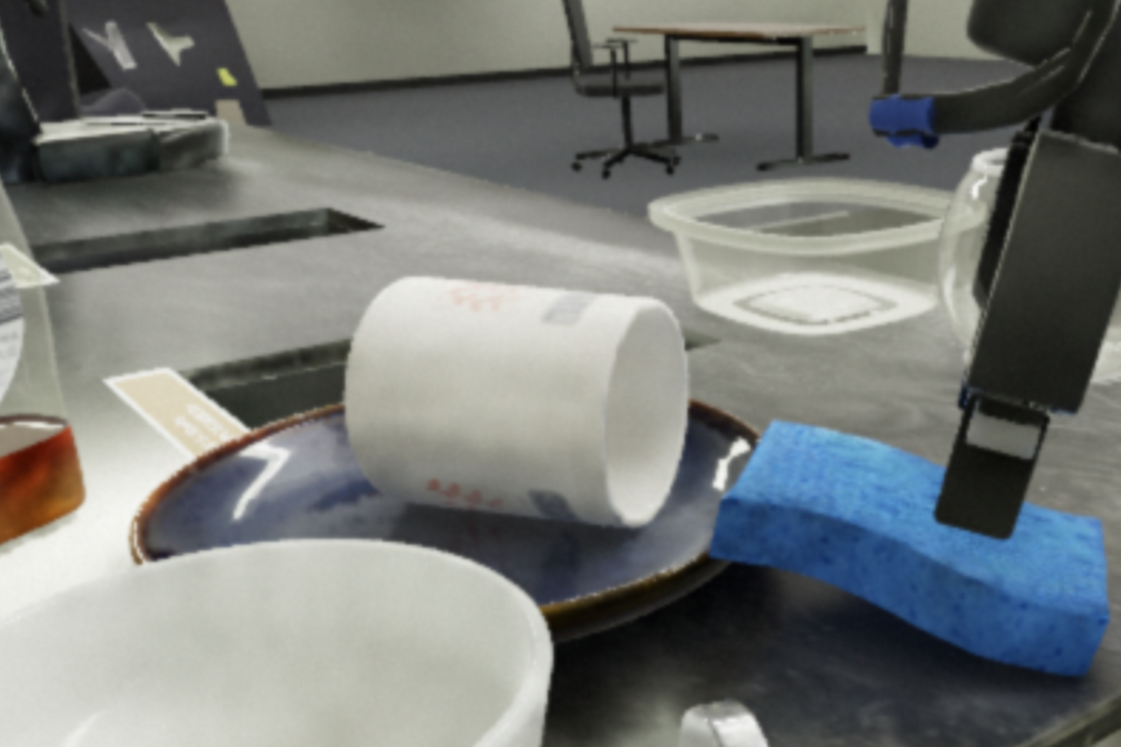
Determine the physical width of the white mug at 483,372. About 0.077 metres, judging by the image.
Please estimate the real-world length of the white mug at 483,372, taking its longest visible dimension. 0.123 metres, roughly.
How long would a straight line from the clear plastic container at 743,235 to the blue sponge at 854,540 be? roughly 0.339 metres
